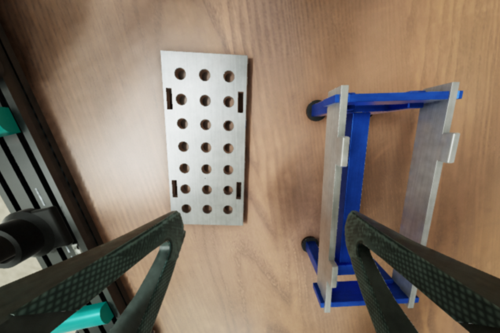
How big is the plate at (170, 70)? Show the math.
True size ≈ 18.4 cm
Edge pixels: (200, 224), (204, 52)
Apparent size = √((204 − 200)² + (224 − 52)²) = 172 px
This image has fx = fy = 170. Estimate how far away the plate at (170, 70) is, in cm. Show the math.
Distance = focal length × true size ÷ apparent size = 170 × 18.4 ÷ 172 = 18.2 cm
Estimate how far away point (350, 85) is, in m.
0.18
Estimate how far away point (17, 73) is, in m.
0.17
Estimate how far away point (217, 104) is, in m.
0.18
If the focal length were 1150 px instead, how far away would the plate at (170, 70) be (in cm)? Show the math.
Distance = focal length × true size ÷ apparent size = 1150 × 18.4 ÷ 172 = 123.0 cm
